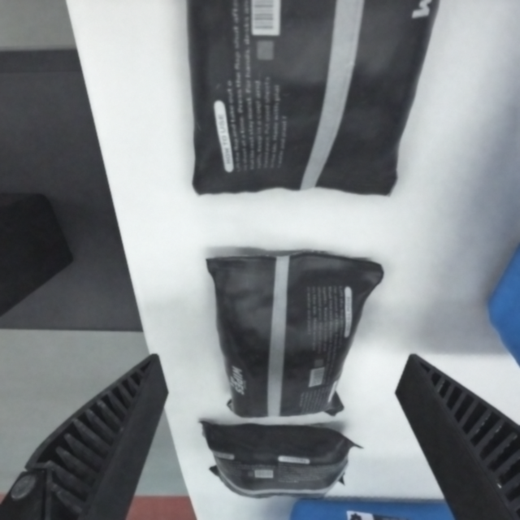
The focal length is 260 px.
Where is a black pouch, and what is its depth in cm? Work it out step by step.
Pixel: (271, 469)
Opposite edges: (214, 459), (348, 464)
Apparent size = √((348 - 214)² + (464 - 459)²) = 134 px
Actual size ≈ 11.0 cm
Distance from the camera = focal length × actual size / apparent size = 260 × 11.0 / 134 = 21.3 cm
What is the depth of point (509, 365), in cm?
18.3
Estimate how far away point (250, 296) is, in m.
0.130
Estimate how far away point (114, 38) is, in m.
0.097
